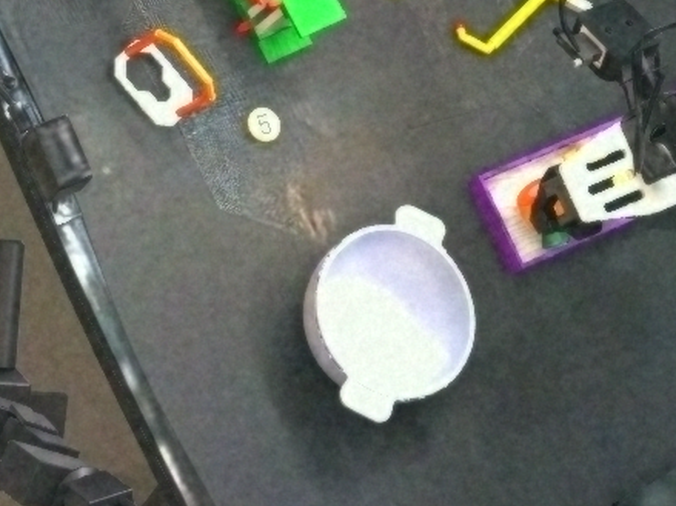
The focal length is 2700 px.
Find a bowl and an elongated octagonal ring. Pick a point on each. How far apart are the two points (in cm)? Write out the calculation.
Bowl: at (385, 320), depth ≈ 186.8 cm
Elongated octagonal ring: at (148, 103), depth ≈ 183.6 cm
Gap across the image ≈ 22.0 cm
Depth gap = 186.8 - 183.6 = 3.2 cm
Straight-line distance = sqrt(gap across the image^2 + depth gap^2) = sqrt(22.0^2 + 3.2^2) = 22.2 cm
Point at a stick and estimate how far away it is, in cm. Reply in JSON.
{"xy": [498, 39], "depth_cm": 198.1}
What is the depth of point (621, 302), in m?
1.968
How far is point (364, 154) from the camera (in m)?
1.908
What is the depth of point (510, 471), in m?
1.881
